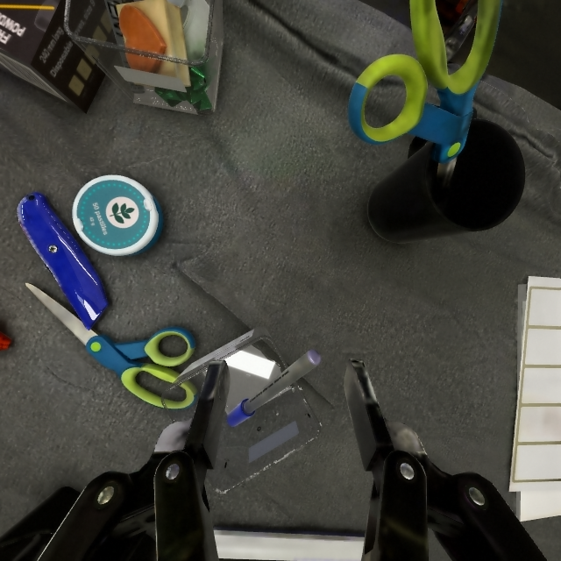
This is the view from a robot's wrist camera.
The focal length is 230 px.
Of the two candidates, the blue box cutter at (37,228) and the pen at (287,379), the one nearest the TCP is the pen.
The left/right gap between the gripper fingers and the transparent container at (125,63) measures 0.125 meters to the left.
Compared with the jaws, pixel (94,459) is off to the left.
The axial distance from the jaws to the transparent container at (125,63) is 0.166 meters.
The gap from the gripper tips to pixel (75,295) is around 0.237 meters.
